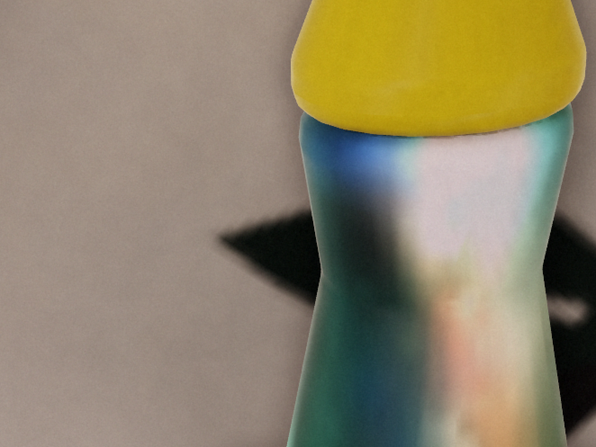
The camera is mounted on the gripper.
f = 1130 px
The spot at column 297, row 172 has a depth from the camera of 4 inches.
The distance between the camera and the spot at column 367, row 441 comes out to 4 inches.
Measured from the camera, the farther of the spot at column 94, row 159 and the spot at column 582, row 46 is the spot at column 94, row 159.
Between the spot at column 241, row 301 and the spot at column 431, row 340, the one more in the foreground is the spot at column 431, row 340.
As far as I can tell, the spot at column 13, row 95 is 4 inches from the camera.
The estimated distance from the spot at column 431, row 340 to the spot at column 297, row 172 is 1 inch.
